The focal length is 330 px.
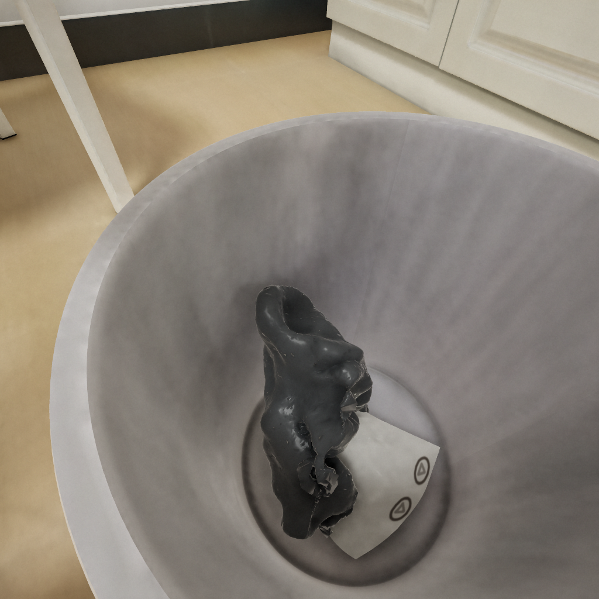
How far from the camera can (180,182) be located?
5.44 inches

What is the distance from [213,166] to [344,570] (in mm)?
286

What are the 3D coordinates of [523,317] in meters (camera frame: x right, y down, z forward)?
(0.135, 0.011, 0.201)

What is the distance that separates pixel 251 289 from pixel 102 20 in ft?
3.191

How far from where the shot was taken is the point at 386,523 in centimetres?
23.8

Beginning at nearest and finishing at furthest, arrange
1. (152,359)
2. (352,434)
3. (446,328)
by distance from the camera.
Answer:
(152,359) < (352,434) < (446,328)

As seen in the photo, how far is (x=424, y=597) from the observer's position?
18.0cm

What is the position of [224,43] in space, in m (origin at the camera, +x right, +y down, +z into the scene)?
(-0.214, -0.735, 0.962)

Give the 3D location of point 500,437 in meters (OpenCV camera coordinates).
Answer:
(0.137, 0.094, 0.228)

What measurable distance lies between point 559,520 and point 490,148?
18.1 centimetres

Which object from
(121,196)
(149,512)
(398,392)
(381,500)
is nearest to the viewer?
(149,512)

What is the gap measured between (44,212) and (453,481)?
2.021ft

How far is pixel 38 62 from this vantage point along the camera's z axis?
787 mm

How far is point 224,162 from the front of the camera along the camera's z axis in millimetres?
154

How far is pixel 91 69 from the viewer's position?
0.837 metres

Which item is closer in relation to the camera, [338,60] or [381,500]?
[381,500]

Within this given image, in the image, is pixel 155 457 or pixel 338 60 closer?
pixel 155 457

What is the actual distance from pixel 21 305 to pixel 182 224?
0.367 m

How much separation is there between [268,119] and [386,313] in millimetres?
580

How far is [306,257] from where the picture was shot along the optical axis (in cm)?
23.6

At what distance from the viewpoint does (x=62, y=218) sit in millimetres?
486

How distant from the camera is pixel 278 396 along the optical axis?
208 mm

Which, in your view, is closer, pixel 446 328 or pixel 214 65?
pixel 446 328
